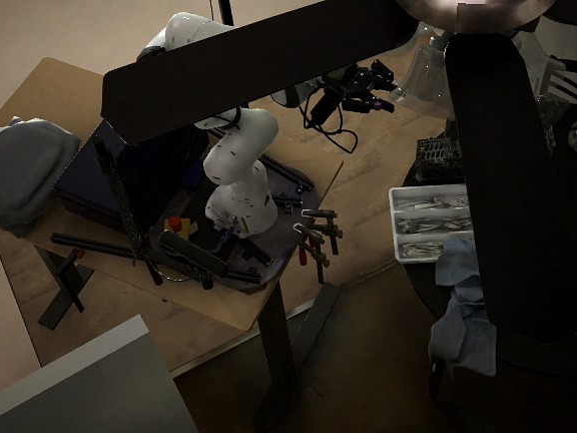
(1) From the camera's point of view, which is nearer: the ceiling fan blades near <517, 283> or point <412, 348>?
Solution: ceiling fan blades near <517, 283>
(2) What's the range from the camera to the cloth towel near <459, 267>? In cm, please. Digits only.
Solution: 268
(3) How far apart, point to point, are the ceiling fan blades near <517, 283> and the dishwasher cutlery basket near <446, 153>? In cm, please. Digits only.
Solution: 173
(4) distance point <571, 380> and the cloth towel near <459, 267>
In cm, please. Digits only.
Solution: 94
(5) Could you work out the distance between the cutlery tray near <457, 192> and point <241, 287>? In cm, please. Digits only.
Solution: 86
